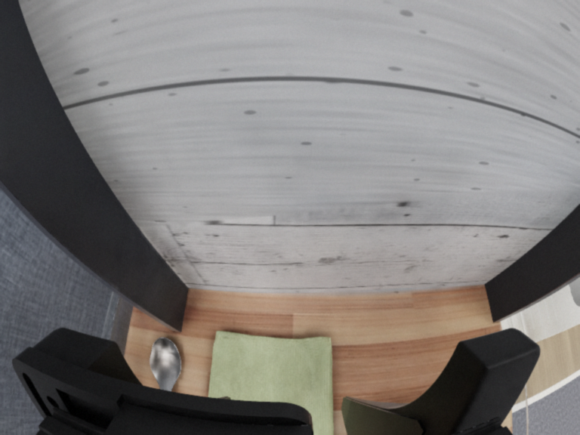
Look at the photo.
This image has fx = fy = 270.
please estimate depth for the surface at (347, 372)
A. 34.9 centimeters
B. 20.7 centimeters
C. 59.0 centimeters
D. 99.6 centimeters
B. 20.7 centimeters
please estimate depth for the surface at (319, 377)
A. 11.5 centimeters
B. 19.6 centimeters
B. 19.6 centimeters
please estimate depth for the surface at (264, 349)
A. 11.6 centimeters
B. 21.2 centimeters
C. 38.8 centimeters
B. 21.2 centimeters
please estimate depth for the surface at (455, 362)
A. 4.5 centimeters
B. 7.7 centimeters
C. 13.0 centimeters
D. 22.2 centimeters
A. 4.5 centimeters
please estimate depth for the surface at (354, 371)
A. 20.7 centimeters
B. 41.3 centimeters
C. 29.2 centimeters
A. 20.7 centimeters
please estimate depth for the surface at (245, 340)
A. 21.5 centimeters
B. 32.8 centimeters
A. 21.5 centimeters
